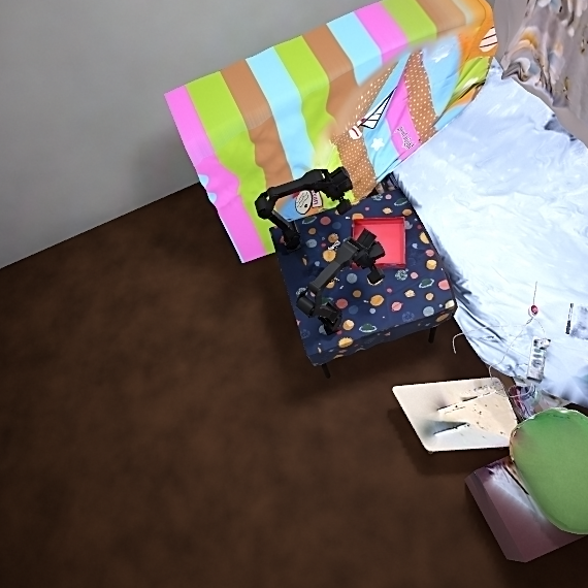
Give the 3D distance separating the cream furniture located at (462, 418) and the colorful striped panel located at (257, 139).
approximately 1.50 meters
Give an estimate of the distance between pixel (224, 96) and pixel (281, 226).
approximately 0.61 meters
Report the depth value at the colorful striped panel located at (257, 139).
approximately 2.20 meters
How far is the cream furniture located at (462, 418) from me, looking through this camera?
approximately 2.22 meters
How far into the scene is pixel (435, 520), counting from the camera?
approximately 2.30 meters
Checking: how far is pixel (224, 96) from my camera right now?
approximately 2.17 meters
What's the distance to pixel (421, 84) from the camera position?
approximately 2.35 meters
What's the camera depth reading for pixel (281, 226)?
approximately 2.22 meters
